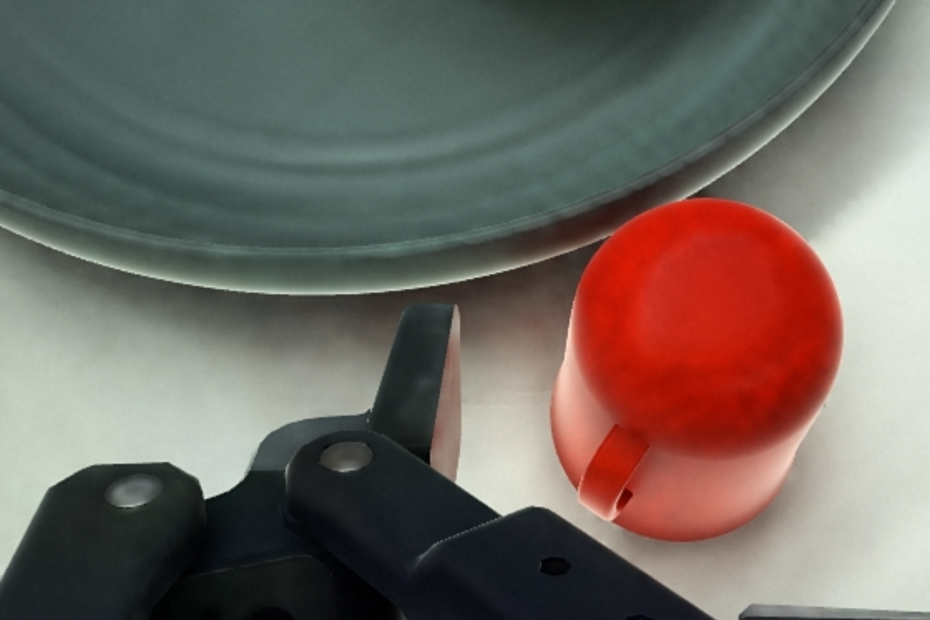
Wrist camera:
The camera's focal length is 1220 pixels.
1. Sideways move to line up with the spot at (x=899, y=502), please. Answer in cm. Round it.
3 cm to the right
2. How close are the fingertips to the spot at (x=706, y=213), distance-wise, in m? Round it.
0.02 m
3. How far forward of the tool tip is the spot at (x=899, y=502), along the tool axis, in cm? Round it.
3 cm
